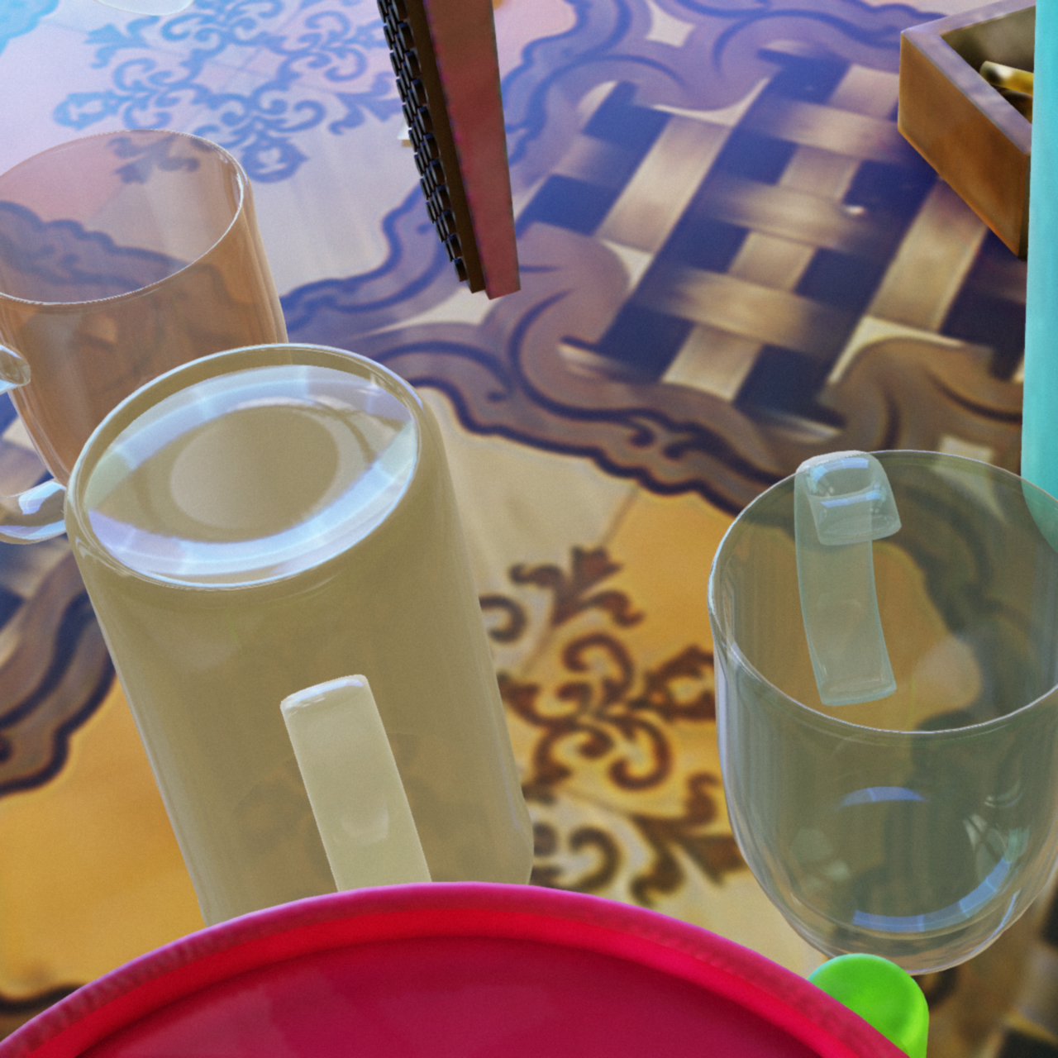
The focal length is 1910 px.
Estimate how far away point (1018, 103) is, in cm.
60.1
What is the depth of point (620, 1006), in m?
0.20
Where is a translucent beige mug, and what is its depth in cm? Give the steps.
Location: (293, 711)
Edges: (118, 677), (477, 594)
Size in the image = √((477 − 118)² + (677 − 594)²) = 368 px
True size ≈ 7.0 cm
Depth = focal length × true size ÷ size in the image = 1910 × 7.0 ÷ 368 = 36.3 cm
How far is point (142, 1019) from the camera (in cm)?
20.4
